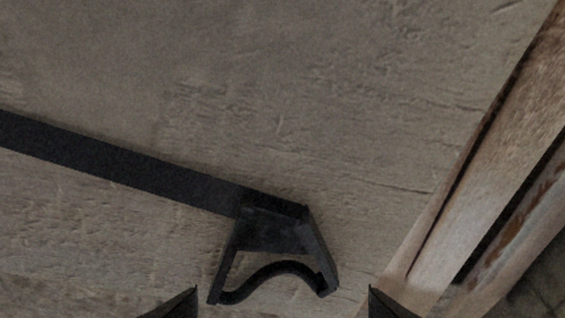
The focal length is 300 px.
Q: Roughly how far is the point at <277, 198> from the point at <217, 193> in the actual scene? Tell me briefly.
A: That's roughly 0.040 m.
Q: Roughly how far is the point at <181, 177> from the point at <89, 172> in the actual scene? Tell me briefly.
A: That's roughly 0.058 m.
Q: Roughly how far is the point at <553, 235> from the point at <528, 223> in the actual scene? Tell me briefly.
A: That's roughly 0.138 m.
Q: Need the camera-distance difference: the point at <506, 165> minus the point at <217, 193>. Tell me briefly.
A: Close to 0.711 m.
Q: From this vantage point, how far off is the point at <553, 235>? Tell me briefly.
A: About 1.123 m.
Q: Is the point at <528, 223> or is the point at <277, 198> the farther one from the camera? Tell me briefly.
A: The point at <528, 223> is further away.
